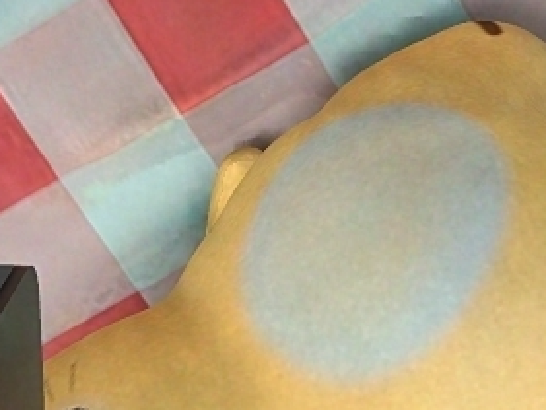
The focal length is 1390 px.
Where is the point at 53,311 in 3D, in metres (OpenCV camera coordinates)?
(-0.064, 0.031, 0.407)

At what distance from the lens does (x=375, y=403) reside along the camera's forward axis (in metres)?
0.287

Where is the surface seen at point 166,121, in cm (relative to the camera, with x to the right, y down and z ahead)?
(-2.9, -2.3, 38.5)

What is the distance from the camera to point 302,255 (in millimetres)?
300

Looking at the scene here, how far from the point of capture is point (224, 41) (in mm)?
378

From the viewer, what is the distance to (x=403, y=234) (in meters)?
0.290

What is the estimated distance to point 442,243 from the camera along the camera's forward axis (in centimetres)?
28.7

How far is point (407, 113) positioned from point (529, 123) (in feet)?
0.091

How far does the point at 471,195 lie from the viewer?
0.291 meters

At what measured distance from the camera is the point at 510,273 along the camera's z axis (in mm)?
285

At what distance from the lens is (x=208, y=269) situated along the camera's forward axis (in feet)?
1.038

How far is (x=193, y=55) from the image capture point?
0.379 metres

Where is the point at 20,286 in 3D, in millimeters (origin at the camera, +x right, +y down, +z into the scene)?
(-26, 8, 144)
